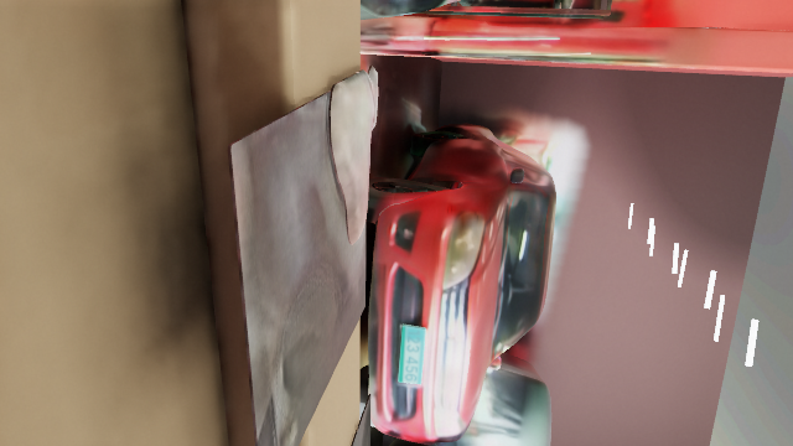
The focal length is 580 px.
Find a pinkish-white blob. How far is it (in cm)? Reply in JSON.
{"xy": [348, 98], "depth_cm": 19.2}
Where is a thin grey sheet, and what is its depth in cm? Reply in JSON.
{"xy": [291, 213], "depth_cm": 15.9}
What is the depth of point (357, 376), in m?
0.27
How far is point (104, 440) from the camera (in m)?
0.14
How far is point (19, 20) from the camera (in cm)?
10.3
